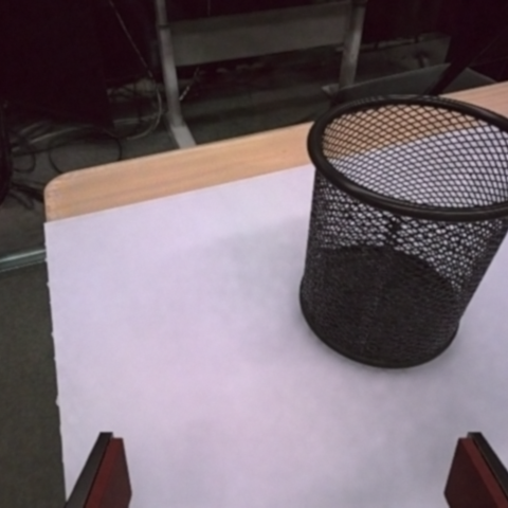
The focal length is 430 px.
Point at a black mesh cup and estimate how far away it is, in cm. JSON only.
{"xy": [372, 302], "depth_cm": 17.8}
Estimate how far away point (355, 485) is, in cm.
16.9
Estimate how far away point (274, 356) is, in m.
0.212
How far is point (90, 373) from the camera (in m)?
0.205
